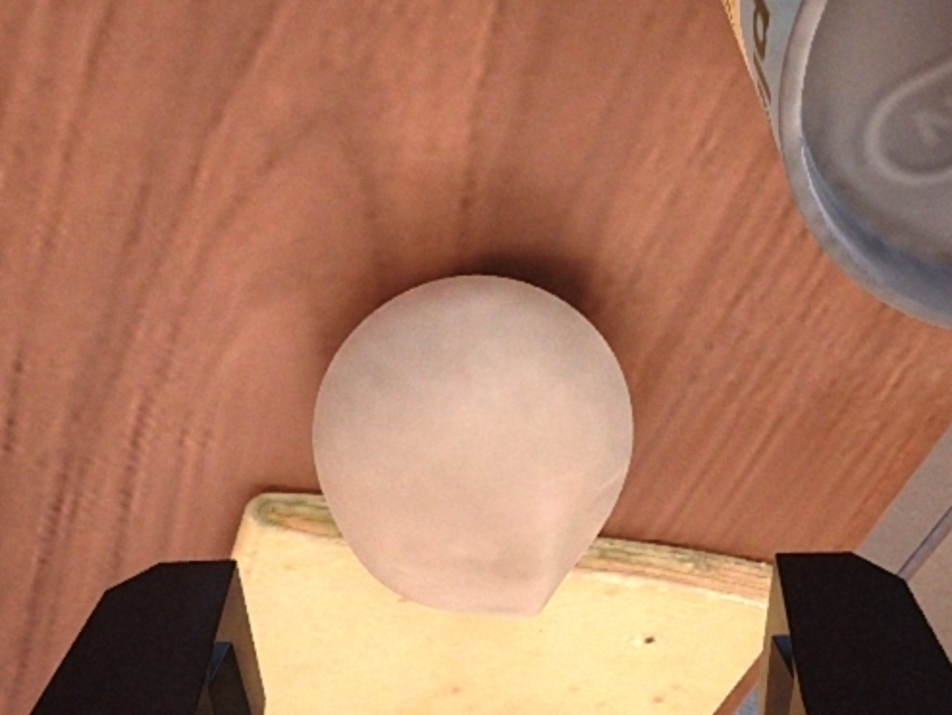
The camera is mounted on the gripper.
Which of the surface at (889, 251) or the surface at (781, 471) is nearest the gripper's fingertips? Answer: the surface at (889, 251)
From the jaws, how far left or right is the surface at (338, 318), in meters? Answer: 0.026 m to the left
In the direction the fingers point, how far is the surface at (338, 318) ahead of the jaws, in meters? Answer: 0.075 m
